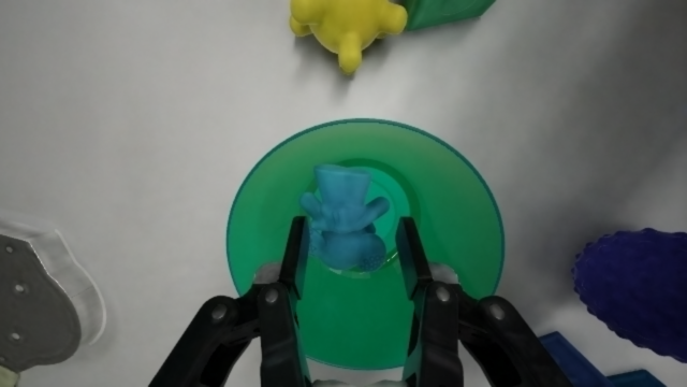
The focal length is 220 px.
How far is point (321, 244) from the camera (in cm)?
16.7
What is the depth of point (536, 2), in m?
0.152
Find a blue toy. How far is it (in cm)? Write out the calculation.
Pixel: (355, 218)
Endpoints: (339, 269), (346, 167)
Size in pixels = √((346 - 339)² + (269 - 167)²) = 102 px
True size ≈ 8.0 cm
Distance from the camera = focal length × true size / size in pixels = 220 × 8.0 / 102 = 17.3 cm
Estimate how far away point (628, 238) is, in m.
0.154
